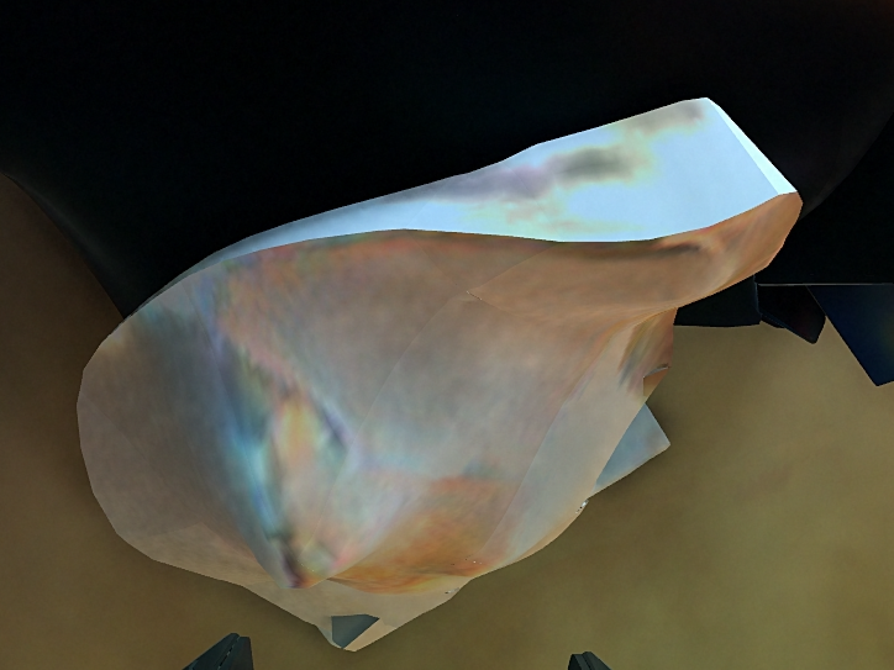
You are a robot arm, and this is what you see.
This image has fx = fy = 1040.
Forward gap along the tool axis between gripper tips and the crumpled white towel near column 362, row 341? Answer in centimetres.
Approx. 10.3 centimetres

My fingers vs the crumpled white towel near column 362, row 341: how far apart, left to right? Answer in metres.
Left by 0.016 metres

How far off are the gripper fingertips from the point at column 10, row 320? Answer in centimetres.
Approx. 28.1 centimetres

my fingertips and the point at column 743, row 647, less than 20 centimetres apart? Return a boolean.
False

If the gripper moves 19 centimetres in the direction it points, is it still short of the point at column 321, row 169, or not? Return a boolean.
False

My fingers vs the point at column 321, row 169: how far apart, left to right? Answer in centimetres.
Left by 2.8 centimetres

